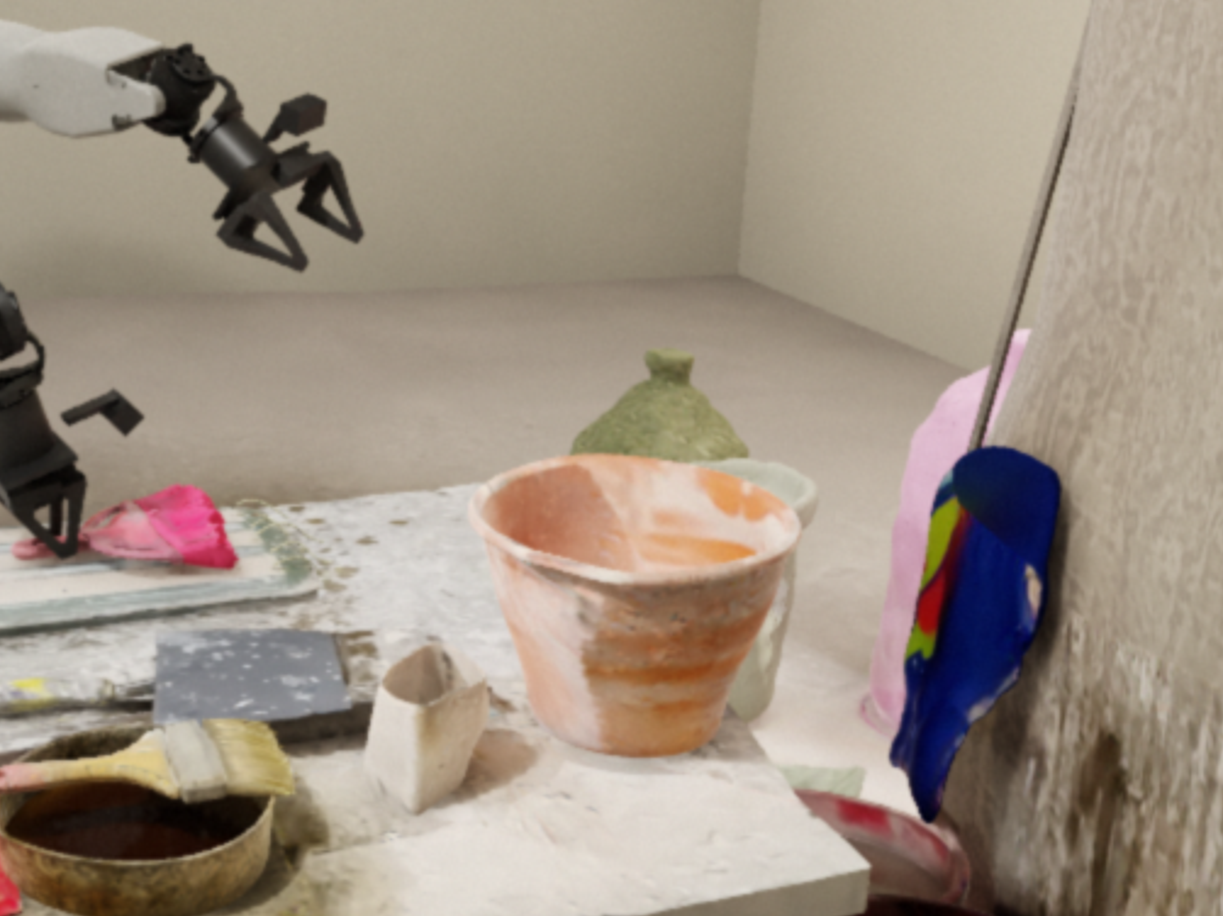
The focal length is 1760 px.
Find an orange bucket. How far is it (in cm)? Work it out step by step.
Location: (627, 666)
Edge pixels: (475, 533), (749, 652)
Size in the image = √((749 - 475)² + (652 - 533)²) = 299 px
Real size ≈ 21.5 cm
Distance from the camera = focal length × real size / size in the image = 1760 × 21.5 / 299 = 126.6 cm
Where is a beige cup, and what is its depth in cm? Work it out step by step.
Location: (439, 719)
Edge pixels: (389, 806), (456, 648)
Size in the image = √((456 - 389)² + (806 - 648)²) = 172 px
Real size ≈ 12.4 cm
Distance from the camera = focal length × real size / size in the image = 1760 × 12.4 / 172 = 126.9 cm
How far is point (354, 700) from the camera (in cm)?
128.5
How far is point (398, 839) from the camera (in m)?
1.166
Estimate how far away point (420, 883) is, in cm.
112.3
